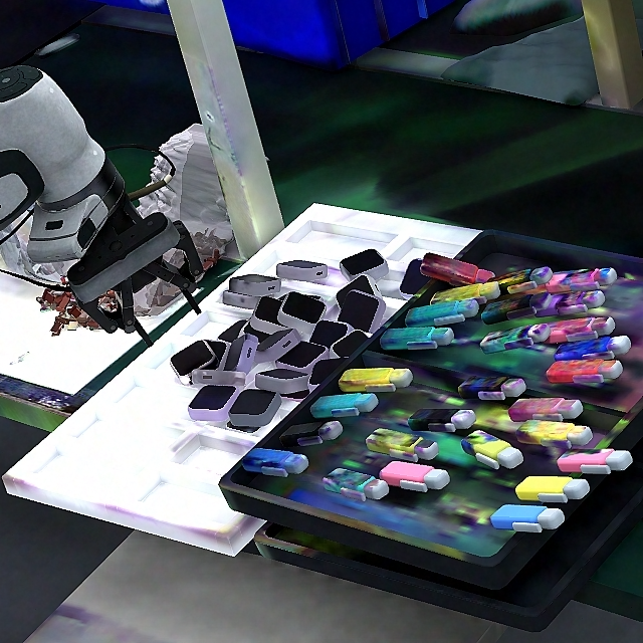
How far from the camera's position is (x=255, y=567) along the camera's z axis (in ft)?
10.326

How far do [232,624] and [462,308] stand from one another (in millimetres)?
634

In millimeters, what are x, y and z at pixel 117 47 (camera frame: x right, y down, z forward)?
(-295, -394, 3671)

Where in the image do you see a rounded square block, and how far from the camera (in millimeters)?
(258,406), 2681 millimeters

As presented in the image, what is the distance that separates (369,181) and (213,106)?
0.972 feet

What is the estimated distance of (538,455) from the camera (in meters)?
2.424

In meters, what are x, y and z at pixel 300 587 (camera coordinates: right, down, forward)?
(-0.025, 0.322, 3.090)

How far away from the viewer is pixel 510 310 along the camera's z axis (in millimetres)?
2584

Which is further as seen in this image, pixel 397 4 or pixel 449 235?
pixel 397 4

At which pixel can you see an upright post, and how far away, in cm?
(210, 56), 288.0 cm

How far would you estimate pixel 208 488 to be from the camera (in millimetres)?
2617

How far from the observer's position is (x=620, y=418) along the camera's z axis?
7.894 feet

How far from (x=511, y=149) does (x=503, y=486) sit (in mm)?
817

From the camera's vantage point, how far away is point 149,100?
3490 mm

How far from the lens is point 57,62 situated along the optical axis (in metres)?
3.674

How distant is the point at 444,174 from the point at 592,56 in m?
0.278

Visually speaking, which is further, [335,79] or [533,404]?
[335,79]

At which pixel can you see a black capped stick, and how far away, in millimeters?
(290,436), 2501 millimeters

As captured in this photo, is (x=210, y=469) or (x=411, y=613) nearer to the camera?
(x=210, y=469)

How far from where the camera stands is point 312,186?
124.57 inches
